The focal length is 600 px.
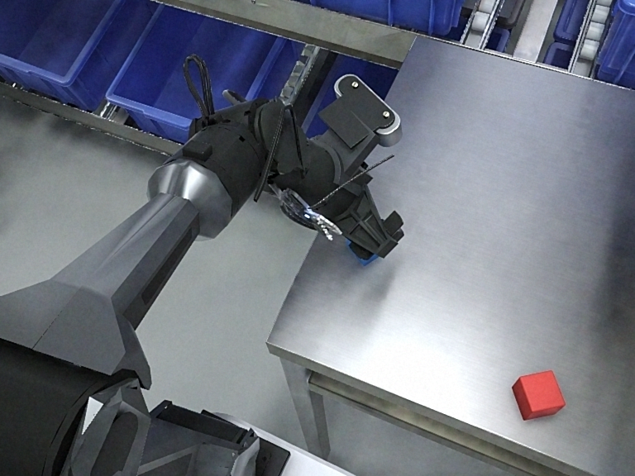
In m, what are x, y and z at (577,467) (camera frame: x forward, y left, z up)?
(0.610, -0.263, -0.232)

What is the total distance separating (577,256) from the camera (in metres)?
0.73

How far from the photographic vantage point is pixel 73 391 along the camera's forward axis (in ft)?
0.84

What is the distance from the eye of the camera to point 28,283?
164.6cm

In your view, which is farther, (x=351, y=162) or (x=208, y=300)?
(x=208, y=300)

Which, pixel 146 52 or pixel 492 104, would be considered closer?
pixel 492 104

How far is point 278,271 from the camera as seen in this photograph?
5.341 feet

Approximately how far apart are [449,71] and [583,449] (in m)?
0.55

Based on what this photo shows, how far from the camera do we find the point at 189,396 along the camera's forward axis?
1468 mm

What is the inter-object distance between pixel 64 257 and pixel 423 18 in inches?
47.65

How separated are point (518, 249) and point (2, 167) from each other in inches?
65.67

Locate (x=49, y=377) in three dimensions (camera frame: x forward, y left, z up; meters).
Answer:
(0.261, 0.116, -0.060)

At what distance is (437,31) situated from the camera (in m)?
0.96

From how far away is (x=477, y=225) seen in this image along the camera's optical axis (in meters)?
0.76

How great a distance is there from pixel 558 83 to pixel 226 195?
66.7 cm

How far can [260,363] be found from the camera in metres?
1.50

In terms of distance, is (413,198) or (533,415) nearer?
(533,415)
